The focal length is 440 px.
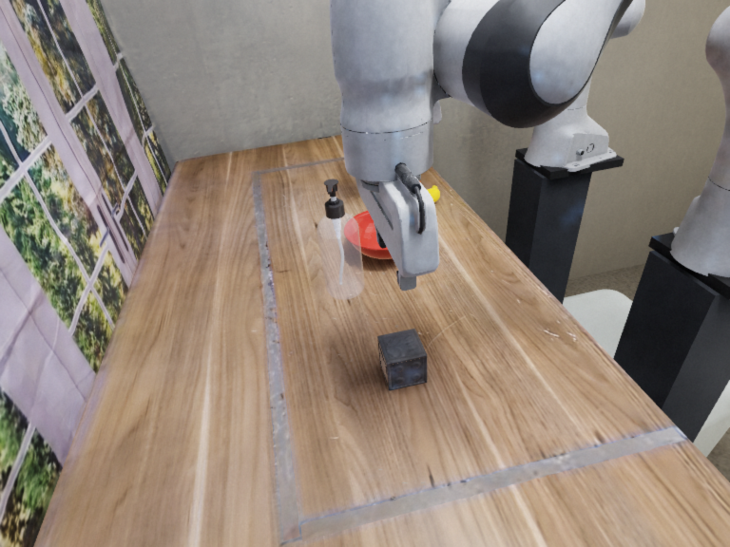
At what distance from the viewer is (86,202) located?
2.490ft

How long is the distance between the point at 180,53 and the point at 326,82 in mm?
437

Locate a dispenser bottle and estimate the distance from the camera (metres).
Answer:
[342,275], 0.737 metres

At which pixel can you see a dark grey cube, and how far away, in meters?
(413, 363), 0.583 meters

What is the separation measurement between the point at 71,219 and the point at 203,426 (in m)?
0.402

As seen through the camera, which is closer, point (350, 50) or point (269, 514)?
point (350, 50)

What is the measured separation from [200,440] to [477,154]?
4.715ft

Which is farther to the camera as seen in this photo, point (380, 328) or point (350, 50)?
point (380, 328)

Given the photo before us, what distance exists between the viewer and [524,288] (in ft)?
2.490

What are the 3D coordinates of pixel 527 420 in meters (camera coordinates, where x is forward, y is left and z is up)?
(0.549, -0.201, -0.182)

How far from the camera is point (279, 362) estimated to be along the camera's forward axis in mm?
666

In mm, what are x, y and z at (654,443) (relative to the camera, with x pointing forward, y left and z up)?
(509, -333, -196)

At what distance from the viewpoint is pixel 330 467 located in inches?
20.47

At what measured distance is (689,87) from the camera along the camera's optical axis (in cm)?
170.7

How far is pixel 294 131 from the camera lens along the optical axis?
148.3 centimetres

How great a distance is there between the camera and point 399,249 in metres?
0.394

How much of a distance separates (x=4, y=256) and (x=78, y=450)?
0.847 ft

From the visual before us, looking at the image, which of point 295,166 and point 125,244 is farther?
point 295,166

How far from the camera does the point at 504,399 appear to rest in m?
0.577
